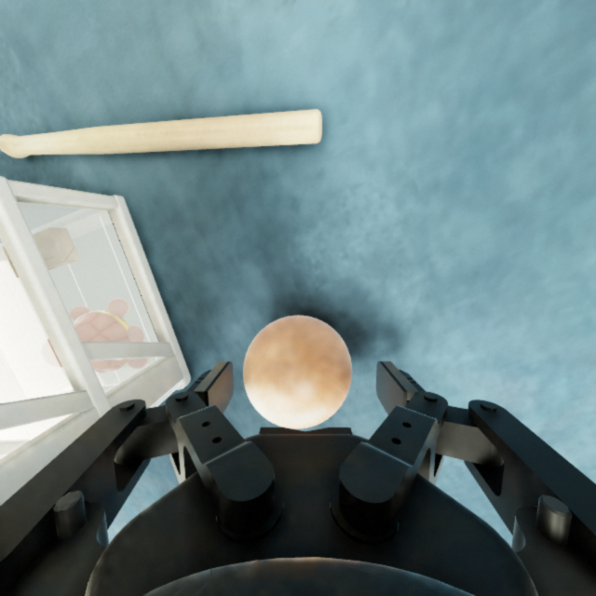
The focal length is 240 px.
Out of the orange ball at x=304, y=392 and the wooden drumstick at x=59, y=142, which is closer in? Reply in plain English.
The orange ball, by the look of it.
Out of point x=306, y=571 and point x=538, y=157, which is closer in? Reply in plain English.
Point x=306, y=571, by the look of it.
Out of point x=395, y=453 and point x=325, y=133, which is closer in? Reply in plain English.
Point x=395, y=453, by the look of it.
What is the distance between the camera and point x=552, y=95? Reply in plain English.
Estimated at 110 millimeters.
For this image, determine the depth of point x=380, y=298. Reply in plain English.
I'd say 150 millimeters.
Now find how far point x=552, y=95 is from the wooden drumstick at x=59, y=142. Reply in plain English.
Best guess: 280 millimeters.
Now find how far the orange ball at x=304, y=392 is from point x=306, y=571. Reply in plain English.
Approximately 90 millimeters.
